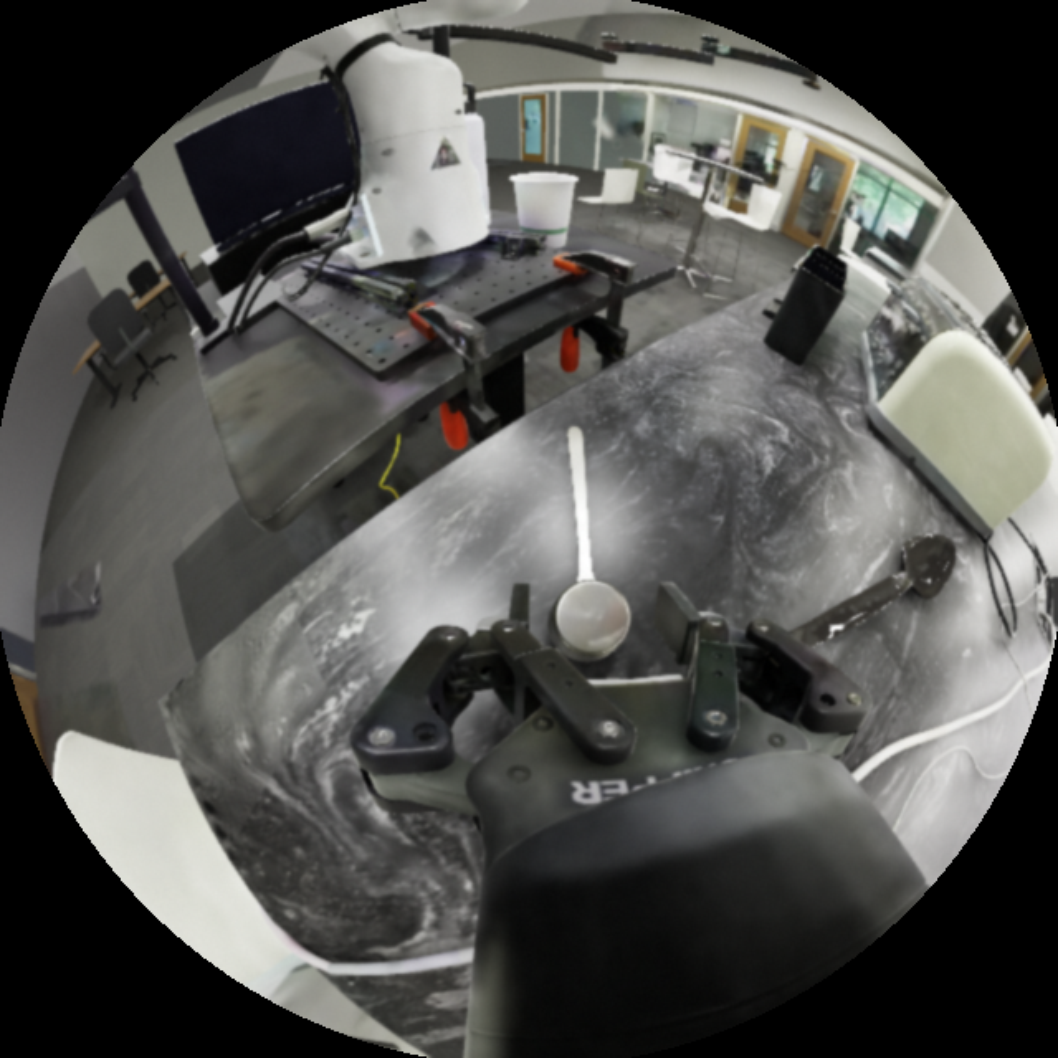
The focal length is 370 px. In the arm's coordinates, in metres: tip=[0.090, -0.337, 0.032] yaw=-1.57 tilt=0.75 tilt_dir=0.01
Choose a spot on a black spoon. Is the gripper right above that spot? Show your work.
Black spoon: at (936, 566)
Going straight down, the gripper lands at: (590, 602)
Error right in the image: about 0.338 m
Error up in the image: about 0.011 m
Image right, in the arm's axes = (cos(yaw), sin(yaw)) = (cos(-1.57), sin(-1.57)) = (0.001, -1.000)
Image up, in the arm's axes = (-sin(yaw), cos(yaw)) = (1.000, 0.001)
Move = error right * image right + error up * image up = 0.338 * (0.001, -1.000) + 0.011 * (1.000, 0.001) = (0.011, -0.338) m
Target = tip + move = (0.090, -0.337) + (0.011, -0.338) = (0.101, -0.675) m
Length of the move = sqrt(0.011^2 + (-0.338)^2) = 0.338 m
Lined up (within 0.02 m)? 0.338 >= 0.02, so no
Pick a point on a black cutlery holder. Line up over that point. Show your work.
Black cutlery holder: at (812, 296)
Going straight down, the gripper lands at: (590, 602)
Error right in the image: about 0.259 m
Error up in the image: about 0.282 m
Image right, in the arm's axes = (cos(yaw), sin(yaw)) = (cos(-1.57), sin(-1.57)) = (0.001, -1.000)
Image up, in the arm's axes = (-sin(yaw), cos(yaw)) = (1.000, 0.001)
Move = error right * image right + error up * image up = 0.259 * (0.001, -1.000) + 0.282 * (1.000, 0.001) = (0.282, -0.259) m
Target = tip + move = (0.090, -0.337) + (0.282, -0.259) = (0.372, -0.596) m
Length of the move = sqrt(0.282^2 + (-0.259)^2) = 0.383 m
Lined up already (within 0.02 m)? 0.383 >= 0.02, so no
